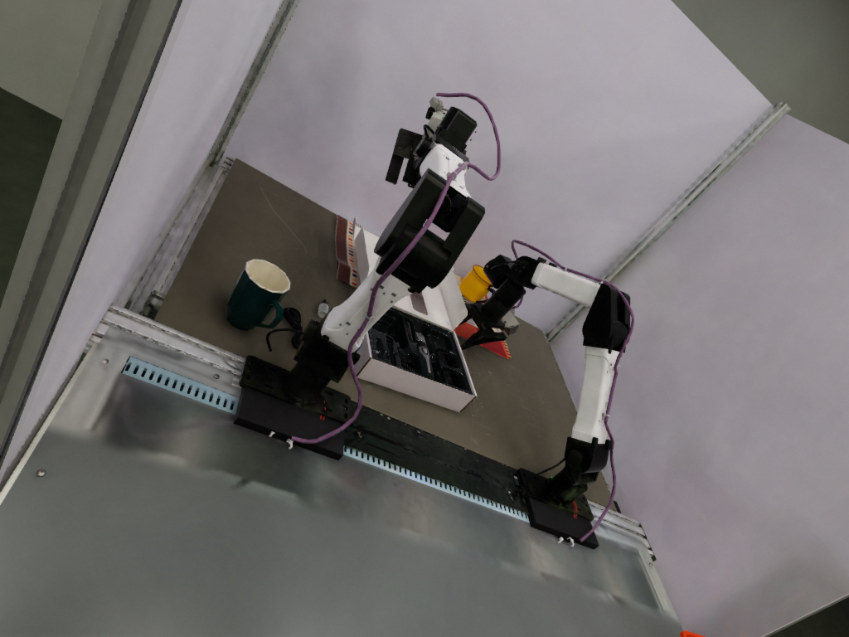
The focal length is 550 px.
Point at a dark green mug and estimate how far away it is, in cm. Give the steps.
Pixel: (255, 289)
Opposite edges: (250, 330), (267, 261)
Size in the image = √((267 - 250)² + (330 - 261)²) = 71 px
Real size ≈ 12.8 cm
Depth = focal length · real size / size in the image = 550 · 12.8 / 71 = 99.2 cm
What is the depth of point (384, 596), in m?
0.769
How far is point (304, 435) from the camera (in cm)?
87.2
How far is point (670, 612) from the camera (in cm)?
115.5
